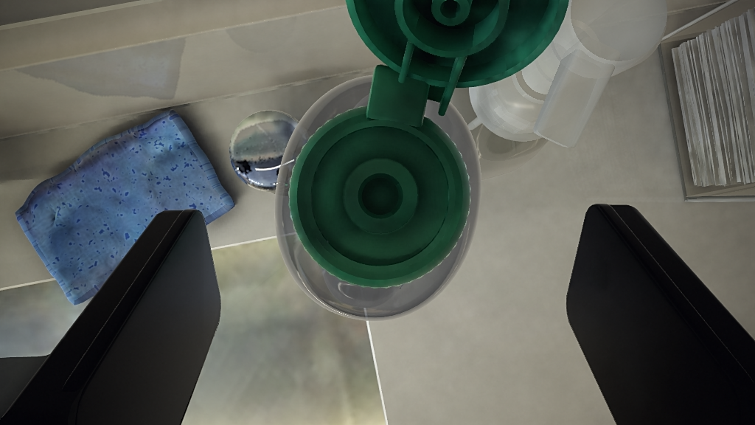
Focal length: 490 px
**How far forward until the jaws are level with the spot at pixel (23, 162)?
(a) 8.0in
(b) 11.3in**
(a) 8.0in

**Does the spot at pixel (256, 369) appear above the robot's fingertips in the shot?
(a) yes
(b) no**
(b) no

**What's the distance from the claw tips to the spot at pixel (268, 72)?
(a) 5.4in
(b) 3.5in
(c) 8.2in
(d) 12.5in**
(c) 8.2in

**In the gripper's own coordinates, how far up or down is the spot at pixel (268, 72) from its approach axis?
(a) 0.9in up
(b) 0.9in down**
(b) 0.9in down

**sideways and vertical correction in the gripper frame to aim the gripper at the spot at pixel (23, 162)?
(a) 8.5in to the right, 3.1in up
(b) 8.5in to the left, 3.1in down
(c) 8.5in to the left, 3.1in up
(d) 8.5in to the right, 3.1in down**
(b) 8.5in to the left, 3.1in down

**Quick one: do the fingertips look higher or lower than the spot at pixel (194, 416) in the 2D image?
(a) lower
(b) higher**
(b) higher

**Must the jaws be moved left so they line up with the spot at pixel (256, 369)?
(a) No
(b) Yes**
(b) Yes

